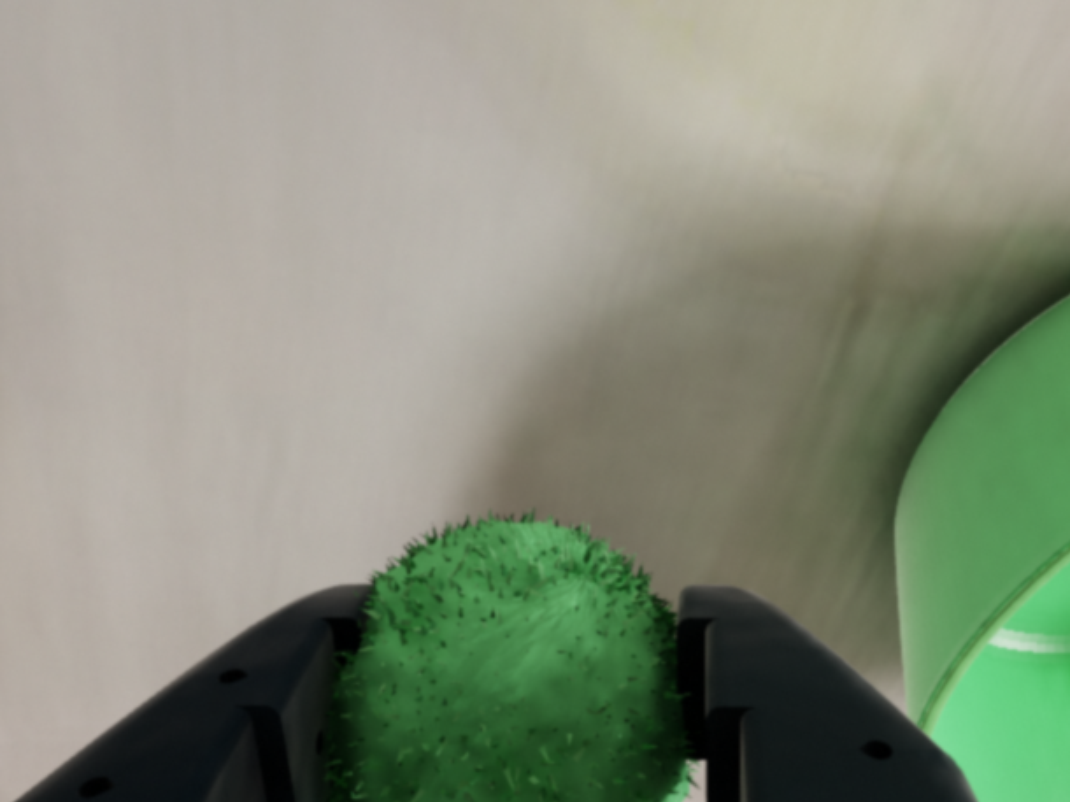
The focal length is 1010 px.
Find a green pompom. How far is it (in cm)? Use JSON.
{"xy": [490, 664], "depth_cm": 6.3}
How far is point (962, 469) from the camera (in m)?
0.13
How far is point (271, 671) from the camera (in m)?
0.06
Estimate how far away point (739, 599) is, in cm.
7.1
